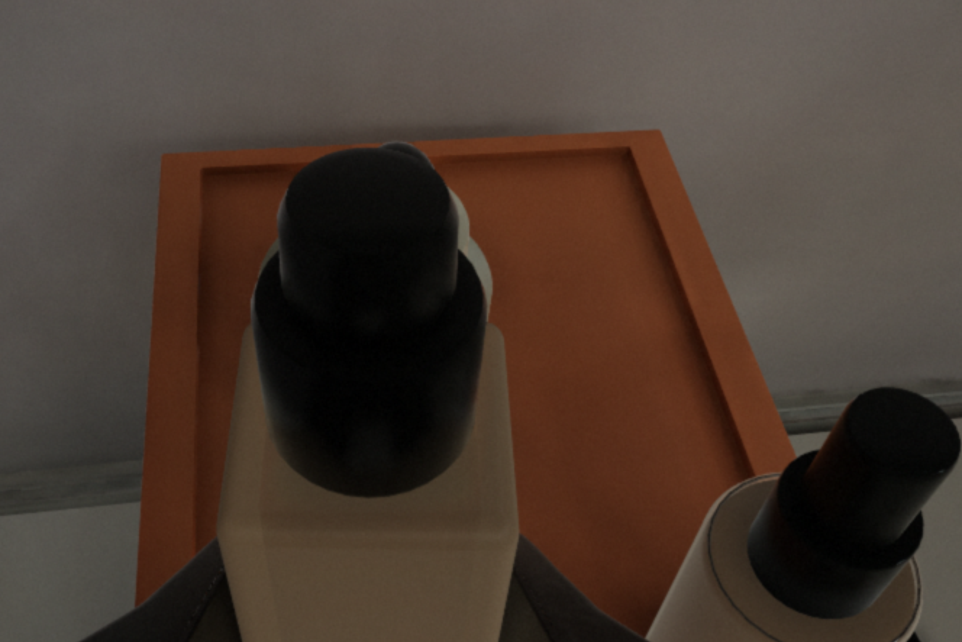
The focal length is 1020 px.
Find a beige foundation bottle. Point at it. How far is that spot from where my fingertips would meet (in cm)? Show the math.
Where the fingertips would meet: pixel (373, 521), depth ≈ 14.2 cm
Beige foundation bottle: pixel (354, 503), depth ≈ 10.7 cm
Forward = object depth - fingertip depth = 10.7 - 14.2 = -3.5 cm
Right of the fingertips ≈ -0.1 cm
Down from the fingertips ≈ -0.6 cm
Straight-line distance = √(forward² + right² + down²) = √((-3.5)² + (-0.1)² + (-0.6)²) = 3.6 cm
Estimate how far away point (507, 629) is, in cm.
12.5
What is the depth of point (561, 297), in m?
0.293
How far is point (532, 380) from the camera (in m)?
0.274
